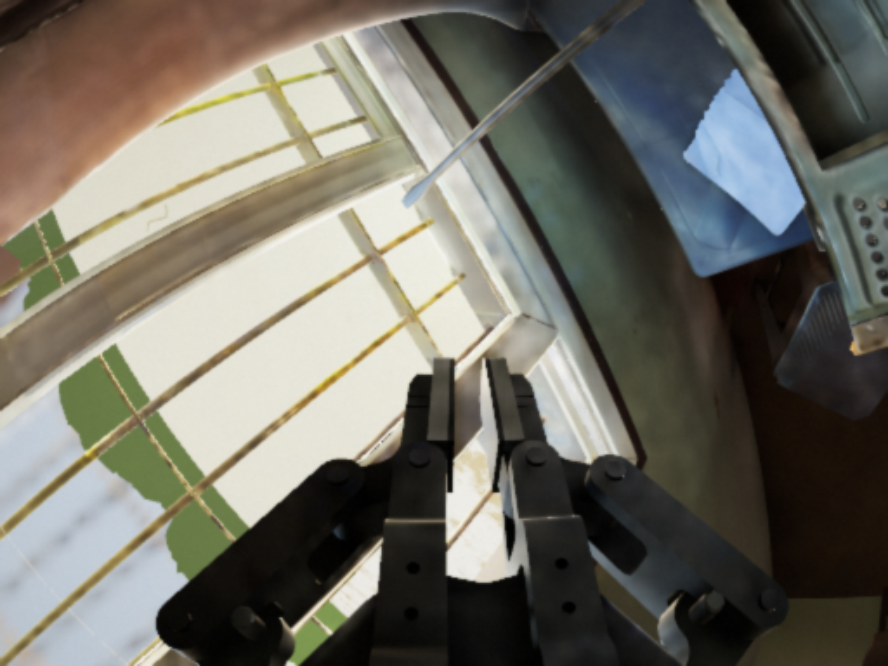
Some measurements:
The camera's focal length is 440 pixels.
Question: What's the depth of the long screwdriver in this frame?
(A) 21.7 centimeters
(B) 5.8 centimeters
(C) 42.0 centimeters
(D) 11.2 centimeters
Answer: D

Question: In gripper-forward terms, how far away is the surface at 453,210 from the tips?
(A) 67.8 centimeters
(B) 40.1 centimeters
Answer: B

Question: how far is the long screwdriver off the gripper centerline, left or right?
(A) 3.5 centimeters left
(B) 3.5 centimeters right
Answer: B

